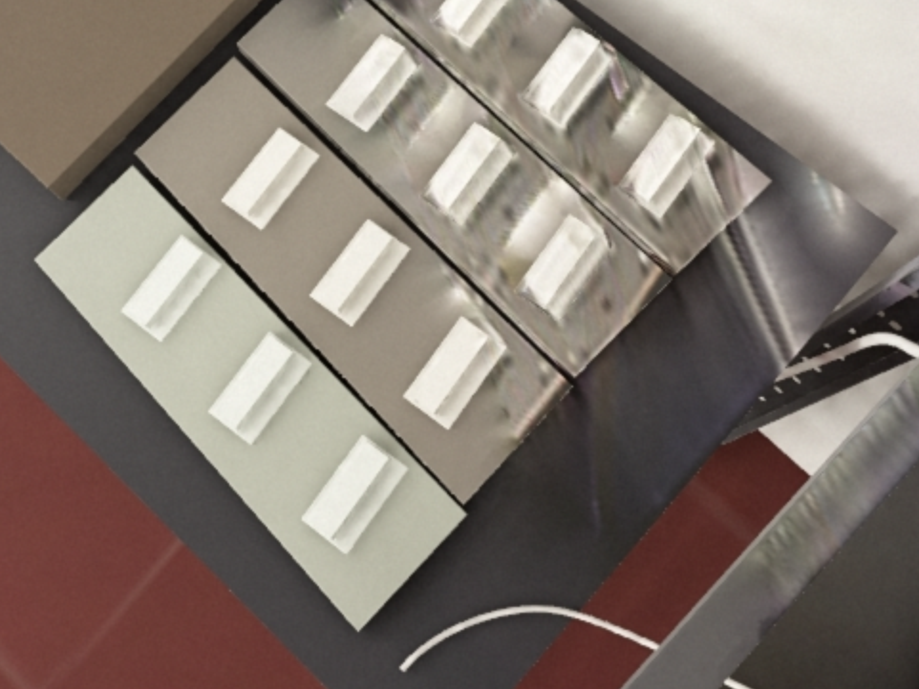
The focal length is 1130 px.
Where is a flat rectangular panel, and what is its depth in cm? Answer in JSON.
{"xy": [629, 176], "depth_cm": 71.6}
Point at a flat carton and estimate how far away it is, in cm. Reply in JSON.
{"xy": [37, 46], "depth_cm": 76.2}
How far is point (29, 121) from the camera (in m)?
0.75
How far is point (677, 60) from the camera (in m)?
0.85
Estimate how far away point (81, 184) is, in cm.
76.4
